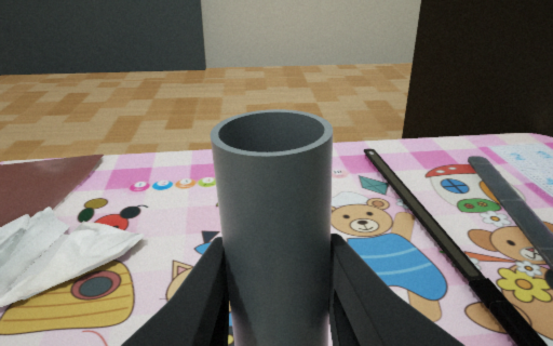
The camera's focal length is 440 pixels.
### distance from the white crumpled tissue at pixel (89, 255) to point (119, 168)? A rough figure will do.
6 in

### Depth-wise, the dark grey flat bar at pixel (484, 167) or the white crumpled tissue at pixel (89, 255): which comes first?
the white crumpled tissue

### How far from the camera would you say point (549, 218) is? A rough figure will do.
14 in

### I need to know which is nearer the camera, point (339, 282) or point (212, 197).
point (339, 282)

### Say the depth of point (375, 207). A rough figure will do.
14 in

